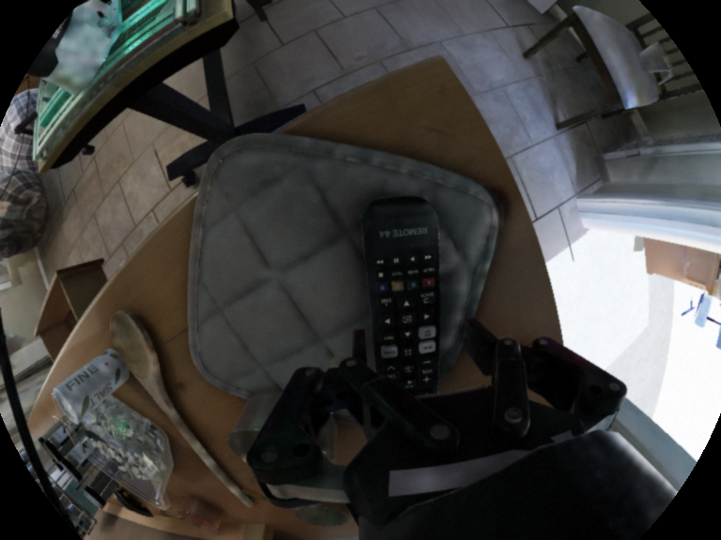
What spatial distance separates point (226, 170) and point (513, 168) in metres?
1.184

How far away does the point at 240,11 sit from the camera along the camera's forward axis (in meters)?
0.795

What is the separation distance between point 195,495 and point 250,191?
0.459 meters

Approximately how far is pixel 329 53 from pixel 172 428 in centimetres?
129.2

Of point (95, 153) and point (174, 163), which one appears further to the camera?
point (95, 153)

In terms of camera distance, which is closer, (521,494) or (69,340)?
(521,494)

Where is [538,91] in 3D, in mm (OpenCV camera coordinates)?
(867, -871, 892)

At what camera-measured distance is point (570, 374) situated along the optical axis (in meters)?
0.085

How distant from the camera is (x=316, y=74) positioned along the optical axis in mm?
897

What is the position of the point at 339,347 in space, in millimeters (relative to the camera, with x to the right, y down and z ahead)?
(-15, 54, 179)

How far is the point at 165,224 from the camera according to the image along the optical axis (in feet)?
0.557

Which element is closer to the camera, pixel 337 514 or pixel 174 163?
pixel 337 514

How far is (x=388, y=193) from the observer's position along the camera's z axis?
6.19 inches

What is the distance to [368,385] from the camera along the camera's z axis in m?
0.090

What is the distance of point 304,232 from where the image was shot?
161 millimetres

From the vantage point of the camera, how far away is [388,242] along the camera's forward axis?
0.464 ft

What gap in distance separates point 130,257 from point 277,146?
0.166 meters
